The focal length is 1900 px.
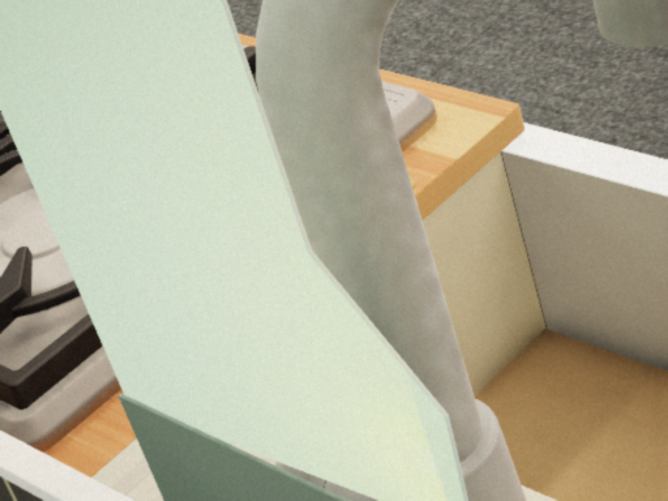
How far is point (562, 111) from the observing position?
5.520ft

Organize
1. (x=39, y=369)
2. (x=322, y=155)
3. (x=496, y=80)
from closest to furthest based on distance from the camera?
(x=322, y=155) → (x=39, y=369) → (x=496, y=80)

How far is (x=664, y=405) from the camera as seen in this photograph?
0.71m

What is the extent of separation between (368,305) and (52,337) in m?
0.25

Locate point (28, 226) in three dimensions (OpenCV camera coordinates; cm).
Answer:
(-11.3, -0.9, 70.0)

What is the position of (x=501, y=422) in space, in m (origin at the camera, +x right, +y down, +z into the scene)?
(0.064, 0.066, 0.725)

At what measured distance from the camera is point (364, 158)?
15.95 inches

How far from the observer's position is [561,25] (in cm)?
180.3

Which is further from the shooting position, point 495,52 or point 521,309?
point 495,52

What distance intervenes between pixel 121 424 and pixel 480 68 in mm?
1196

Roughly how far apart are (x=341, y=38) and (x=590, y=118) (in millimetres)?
1295

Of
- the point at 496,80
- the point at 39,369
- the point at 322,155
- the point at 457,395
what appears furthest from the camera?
the point at 496,80

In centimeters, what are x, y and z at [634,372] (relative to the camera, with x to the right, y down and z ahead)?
(11.6, 4.7, 72.8)

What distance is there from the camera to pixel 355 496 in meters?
0.49

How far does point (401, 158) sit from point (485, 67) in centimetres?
137.7

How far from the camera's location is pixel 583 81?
1.71 m

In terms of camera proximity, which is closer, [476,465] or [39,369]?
[476,465]

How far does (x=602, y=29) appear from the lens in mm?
424

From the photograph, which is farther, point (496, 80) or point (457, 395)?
point (496, 80)

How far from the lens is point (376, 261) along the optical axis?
0.42 meters

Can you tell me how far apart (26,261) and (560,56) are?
115.5 cm

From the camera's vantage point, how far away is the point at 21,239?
0.69 meters

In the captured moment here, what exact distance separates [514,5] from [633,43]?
1457mm
